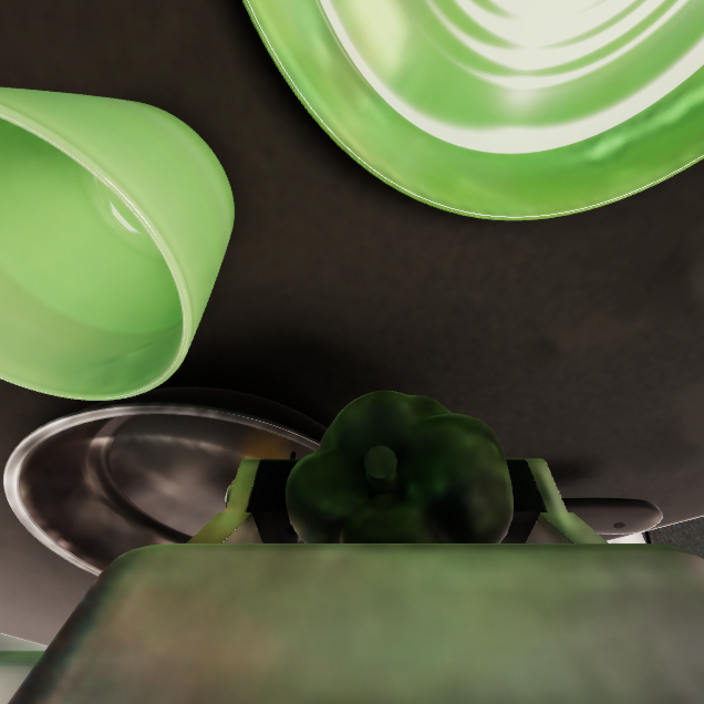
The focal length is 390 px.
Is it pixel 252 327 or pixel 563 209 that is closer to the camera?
pixel 563 209

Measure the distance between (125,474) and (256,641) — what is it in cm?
28.2

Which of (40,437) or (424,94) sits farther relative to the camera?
(40,437)

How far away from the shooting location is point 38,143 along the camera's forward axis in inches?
5.25

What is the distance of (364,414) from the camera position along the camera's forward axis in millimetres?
92

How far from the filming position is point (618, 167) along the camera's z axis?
0.139m

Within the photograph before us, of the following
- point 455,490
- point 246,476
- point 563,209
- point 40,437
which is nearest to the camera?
point 455,490

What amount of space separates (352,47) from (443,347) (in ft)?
0.414

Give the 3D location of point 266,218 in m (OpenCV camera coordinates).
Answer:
(-0.034, -0.053, 0.171)

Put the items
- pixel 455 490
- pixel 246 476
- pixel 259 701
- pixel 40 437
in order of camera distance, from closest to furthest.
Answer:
pixel 259 701
pixel 455 490
pixel 246 476
pixel 40 437

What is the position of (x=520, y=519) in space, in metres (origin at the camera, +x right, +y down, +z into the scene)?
(0.040, 0.040, 0.087)

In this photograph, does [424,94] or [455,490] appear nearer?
[455,490]

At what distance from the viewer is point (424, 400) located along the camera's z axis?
97mm

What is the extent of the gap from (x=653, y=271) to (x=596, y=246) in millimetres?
32

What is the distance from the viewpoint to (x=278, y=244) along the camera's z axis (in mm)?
177

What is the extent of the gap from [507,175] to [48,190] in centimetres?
16.0

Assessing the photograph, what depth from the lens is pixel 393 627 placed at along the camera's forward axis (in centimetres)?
3.9

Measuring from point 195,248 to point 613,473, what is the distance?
11.48 inches

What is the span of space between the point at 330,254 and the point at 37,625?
23.73 inches

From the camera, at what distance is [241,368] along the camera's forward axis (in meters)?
0.218

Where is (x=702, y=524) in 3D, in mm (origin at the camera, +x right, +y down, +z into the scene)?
(1230, 612, 1249)

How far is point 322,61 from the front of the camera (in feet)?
0.431

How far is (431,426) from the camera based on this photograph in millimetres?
84
